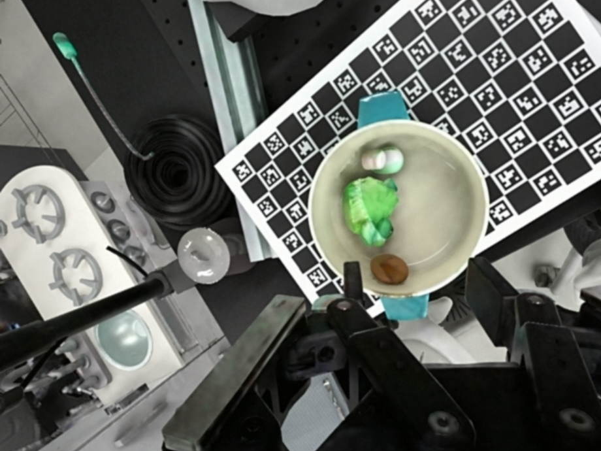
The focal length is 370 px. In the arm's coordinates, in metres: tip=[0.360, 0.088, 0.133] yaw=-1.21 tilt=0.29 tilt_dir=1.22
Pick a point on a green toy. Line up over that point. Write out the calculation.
Green toy: pixel (373, 211)
Spot straight below the gripper: (418, 231)
Gap right in the image ≈ -0.034 m
Gap up in the image ≈ 0.020 m
Image right, in the arm's axes = (cos(yaw), sin(yaw)) = (cos(-1.21), sin(-1.21)) = (0.353, -0.936)
Image up, in the arm's axes = (-sin(yaw), cos(yaw)) = (0.936, 0.353)
Move = gap right × image right + gap up × image up = -0.034 × (0.353, -0.936) + 0.020 × (0.936, 0.353) = (0.007, 0.039) m
New position = tip + move = (0.360, 0.088) + (0.007, 0.039) = (0.367, 0.127) m
Distance to move = √(0.007² + 0.039²) = 0.040 m
Lined up already (within 0.02 m)? 0.040 ≥ 0.02, so no
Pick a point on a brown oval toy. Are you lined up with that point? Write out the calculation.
Brown oval toy: pixel (396, 272)
Spot straight below the gripper: (418, 231)
Gap right in the image ≈ -0.016 m
Gap up in the image ≈ -0.027 m
Image right, in the arm's axes = (cos(yaw), sin(yaw)) = (cos(-1.21), sin(-1.21)) = (0.353, -0.936)
Image up, in the arm's axes = (-sin(yaw), cos(yaw)) = (0.936, 0.353)
Move = gap right × image right + gap up × image up = -0.016 × (0.353, -0.936) + (-0.027) × (0.936, 0.353) = (-0.031, 0.005) m
New position = tip + move = (0.360, 0.088) + (-0.031, 0.005) = (0.329, 0.093) m
Distance to move = √((-0.031)² + 0.005²) = 0.031 m
Lined up (within 0.02 m)? 0.031 ≥ 0.02, so no
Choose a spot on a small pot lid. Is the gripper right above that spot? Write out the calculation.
Small pot lid: pixel (200, 255)
Spot straight below the gripper: (418, 231)
Gap right in the image ≈ -0.204 m
Gap up in the image ≈ -0.021 m
Image right, in the arm's axes = (cos(yaw), sin(yaw)) = (cos(-1.21), sin(-1.21)) = (0.353, -0.936)
Image up, in the arm's axes = (-sin(yaw), cos(yaw)) = (0.936, 0.353)
Move = gap right × image right + gap up × image up = -0.204 × (0.353, -0.936) + (-0.021) × (0.936, 0.353) = (-0.092, 0.184) m
New position = tip + move = (0.360, 0.088) + (-0.092, 0.184) = (0.268, 0.272) m
Distance to move = √((-0.092)² + 0.184²) = 0.206 m
Lined up (within 0.02 m)? 0.206 ≥ 0.02, so no
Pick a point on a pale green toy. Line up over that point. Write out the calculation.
Pale green toy: pixel (387, 165)
Spot straight below the gripper: (418, 231)
Gap right in the image ≈ -0.024 m
Gap up in the image ≈ 0.055 m
Image right, in the arm's axes = (cos(yaw), sin(yaw)) = (cos(-1.21), sin(-1.21)) = (0.353, -0.936)
Image up, in the arm's axes = (-sin(yaw), cos(yaw)) = (0.936, 0.353)
Move = gap right × image right + gap up × image up = -0.024 × (0.353, -0.936) + 0.055 × (0.936, 0.353) = (0.043, 0.042) m
New position = tip + move = (0.360, 0.088) + (0.043, 0.042) = (0.403, 0.130) m
Distance to move = √(0.043² + 0.042²) = 0.060 m
Lined up already (within 0.02 m)? 0.060 ≥ 0.02, so no
